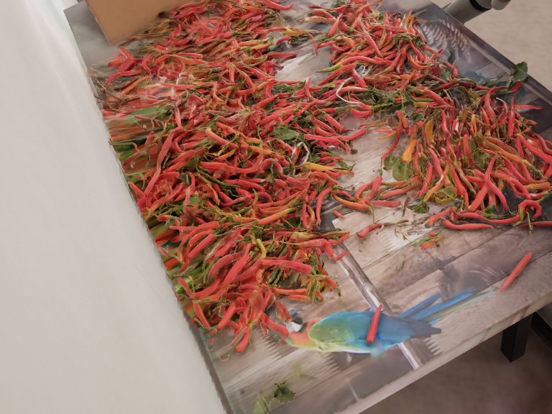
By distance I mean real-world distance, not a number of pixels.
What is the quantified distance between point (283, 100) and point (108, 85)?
0.424 metres

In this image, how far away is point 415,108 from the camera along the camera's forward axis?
105.7 cm

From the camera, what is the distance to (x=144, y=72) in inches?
51.04

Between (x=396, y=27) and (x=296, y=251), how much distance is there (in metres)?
0.535

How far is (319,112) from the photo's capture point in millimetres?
1094

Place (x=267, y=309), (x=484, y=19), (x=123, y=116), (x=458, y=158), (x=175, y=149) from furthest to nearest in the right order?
(x=484, y=19) > (x=123, y=116) > (x=175, y=149) > (x=458, y=158) > (x=267, y=309)

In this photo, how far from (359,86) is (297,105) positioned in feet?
0.406

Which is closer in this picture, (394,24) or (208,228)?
(208,228)

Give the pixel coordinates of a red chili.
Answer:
[513, 274]

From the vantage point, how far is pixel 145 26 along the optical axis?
142.5cm

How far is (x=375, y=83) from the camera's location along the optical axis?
3.642 ft

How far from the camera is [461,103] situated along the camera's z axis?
40.89 inches

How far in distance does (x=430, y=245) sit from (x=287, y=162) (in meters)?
0.272

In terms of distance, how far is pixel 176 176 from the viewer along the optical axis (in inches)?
40.19

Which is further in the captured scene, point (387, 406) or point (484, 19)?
point (484, 19)

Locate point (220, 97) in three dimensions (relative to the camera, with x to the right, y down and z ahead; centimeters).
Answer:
(-10.6, -20.9, 114.6)

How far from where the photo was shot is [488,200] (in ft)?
2.954

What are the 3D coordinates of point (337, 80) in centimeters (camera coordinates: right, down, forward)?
(11.6, -23.9, 113.7)
